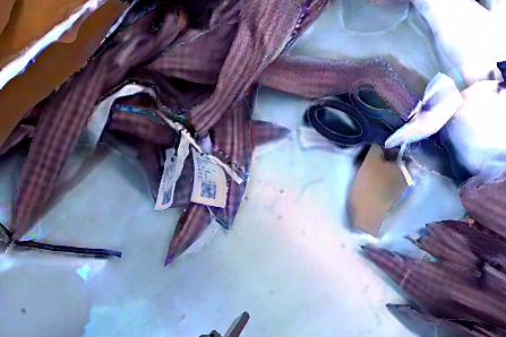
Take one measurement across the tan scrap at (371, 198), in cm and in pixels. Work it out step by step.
True size: about 8.5 cm
Endpoints: (356, 228), (391, 160)
Size in pixels = sqrt((391 - 356)^2 + (228 - 160)^2) = 76 px
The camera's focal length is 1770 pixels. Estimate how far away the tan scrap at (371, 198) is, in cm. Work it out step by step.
Distance from the camera = focal length * true size / size in pixels = 1770 * 8.5 / 76 = 198.0 cm
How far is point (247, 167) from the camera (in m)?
1.93
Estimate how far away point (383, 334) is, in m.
1.91
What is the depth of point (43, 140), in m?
1.91
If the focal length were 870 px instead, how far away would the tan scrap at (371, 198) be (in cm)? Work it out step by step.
Distance from the camera = focal length * true size / size in pixels = 870 * 8.5 / 76 = 97.3 cm
